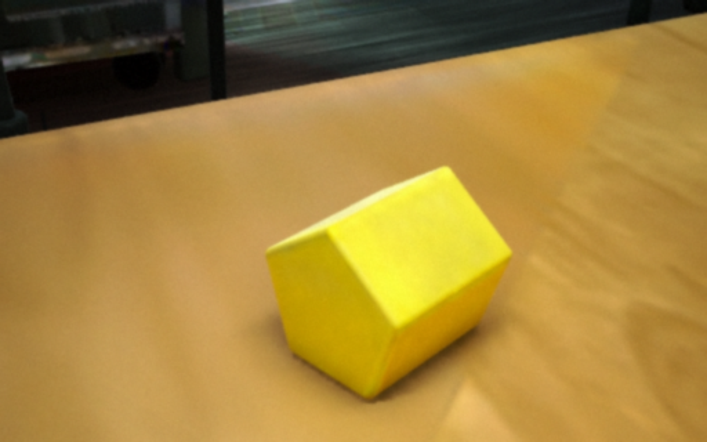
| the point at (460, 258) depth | 9.0 inches |
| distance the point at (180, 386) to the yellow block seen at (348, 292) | 1.8 inches |
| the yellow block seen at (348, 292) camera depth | 8.6 inches |
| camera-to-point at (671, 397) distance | 9.2 inches |
